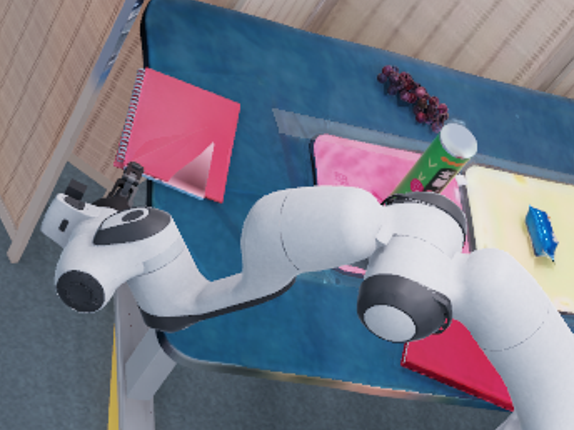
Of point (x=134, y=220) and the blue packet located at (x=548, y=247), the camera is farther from the blue packet located at (x=548, y=247).
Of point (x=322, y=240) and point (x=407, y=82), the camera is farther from point (x=407, y=82).
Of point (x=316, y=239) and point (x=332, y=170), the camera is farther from point (x=332, y=170).
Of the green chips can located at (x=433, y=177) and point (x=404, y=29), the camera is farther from point (x=404, y=29).
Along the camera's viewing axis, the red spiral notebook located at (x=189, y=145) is 2.44 meters out.
